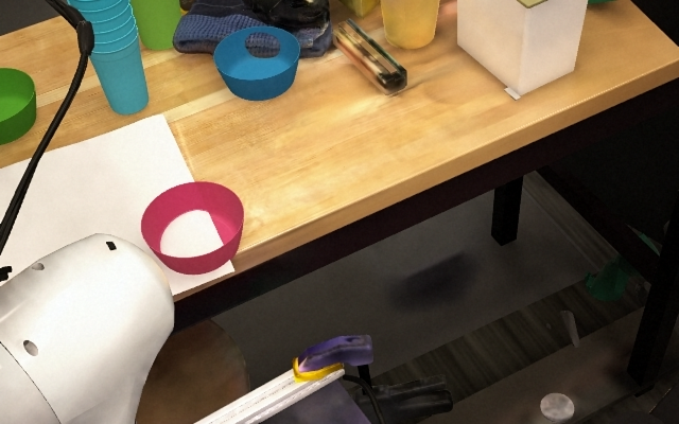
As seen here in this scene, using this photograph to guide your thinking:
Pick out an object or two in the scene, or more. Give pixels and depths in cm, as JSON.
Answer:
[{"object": "blue bowl", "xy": [232, 69], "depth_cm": 132.9}, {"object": "light blue cup", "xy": [133, 34], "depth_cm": 120.6}, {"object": "pink bowl", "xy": [199, 193], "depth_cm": 112.6}, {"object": "stapler", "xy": [376, 69], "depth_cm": 127.5}]

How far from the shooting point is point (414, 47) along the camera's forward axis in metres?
1.339

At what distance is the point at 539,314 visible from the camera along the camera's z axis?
2271 mm

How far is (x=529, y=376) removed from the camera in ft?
6.887

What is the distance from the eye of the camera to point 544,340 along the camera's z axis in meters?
2.218

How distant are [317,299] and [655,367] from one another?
81.0 cm

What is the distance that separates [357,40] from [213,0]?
0.779 feet

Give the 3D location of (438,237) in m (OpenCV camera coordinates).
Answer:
(0.261, 0.068, 2.456)

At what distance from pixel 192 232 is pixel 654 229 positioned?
1.535 m

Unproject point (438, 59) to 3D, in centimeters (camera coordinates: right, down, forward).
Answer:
(14.1, -21.6, 132.4)

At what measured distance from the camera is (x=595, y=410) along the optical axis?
2.032 metres

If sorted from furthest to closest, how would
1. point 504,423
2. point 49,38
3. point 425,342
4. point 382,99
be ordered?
point 425,342, point 504,423, point 49,38, point 382,99

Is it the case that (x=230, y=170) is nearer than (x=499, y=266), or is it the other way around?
(x=230, y=170)

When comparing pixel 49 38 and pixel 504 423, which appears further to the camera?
pixel 504 423

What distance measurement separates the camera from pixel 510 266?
2.378 meters

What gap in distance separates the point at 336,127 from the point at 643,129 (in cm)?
116.2

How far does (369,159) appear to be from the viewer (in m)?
1.196

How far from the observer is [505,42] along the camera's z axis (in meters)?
1.231
